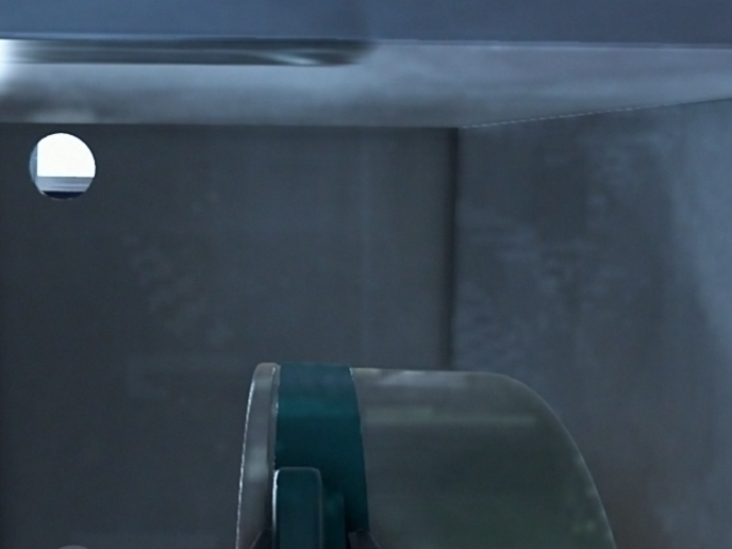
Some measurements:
**Question:** Could you work out the distance between the point at (615, 278) and the point at (665, 499)?
A. 106 mm
B. 50 mm
C. 11 mm
D. 24 mm
**Answer:** B.

**Question:** What distance separates the point at (652, 419) from the camera?
A. 103 mm
B. 167 mm
**Answer:** B.

**Question:** Figure out whether the point at (154, 292) or the point at (615, 278) is nearer the camera.
A. the point at (154, 292)
B. the point at (615, 278)
**Answer:** B.

